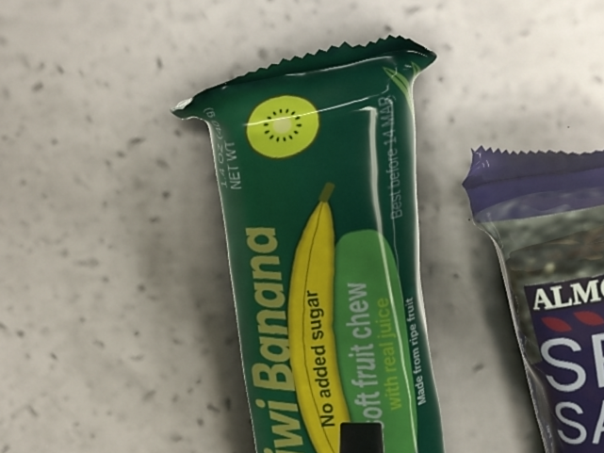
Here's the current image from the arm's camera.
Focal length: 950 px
The point at (x=240, y=162) — depth (mm)? Leave out the unit.
Answer: 193
Measure the point at (x=528, y=17) to the point at (x=228, y=380), straight line. [mm] Leave out the unit.
Answer: 108
How far is the point at (x=43, y=0) to the point at (x=240, y=162) (mm)? Leave out the unit.
Answer: 62
Please report the distance between the lens and the point at (x=367, y=396). [mm] Leave out the unit.
Answer: 200
